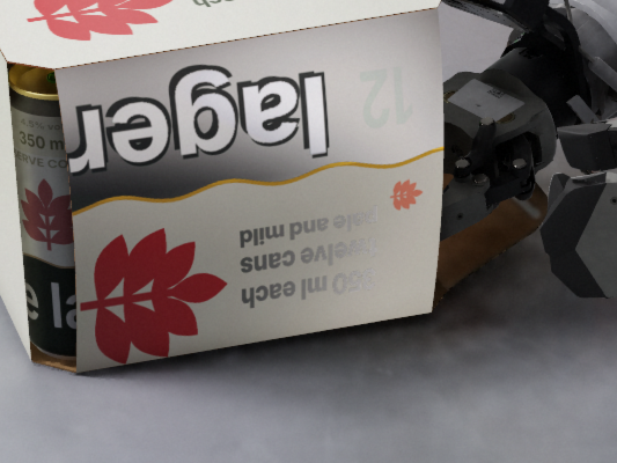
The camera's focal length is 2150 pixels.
Estimate how far from the lens the surface at (511, 8) is. (in inches) Tell me briefly.
Close to 44.2 inches.

Let me know the depth of the surface at (428, 394). (in inches) Tell me briefly.
Roughly 43.7 inches from the viewpoint.

What's the camera depth reading for the surface at (255, 322), in inches? Tell me briefly.
44.9 inches or so.

Distance of the surface at (307, 283) relative to the surface at (440, 270), in inches? Tell me briefly.
Straight line: 4.1 inches.

What is the depth value of the surface at (307, 283), in inches? Tell me briefly.
Estimated at 44.9 inches.

Find the distance between the surface at (185, 383) and the camera. (in inches) Tell me briefly.
Close to 43.9 inches.

Next, the distance between the surface at (511, 8) and the surface at (185, 383). (in inches) Tell me briefly.
~10.2 inches

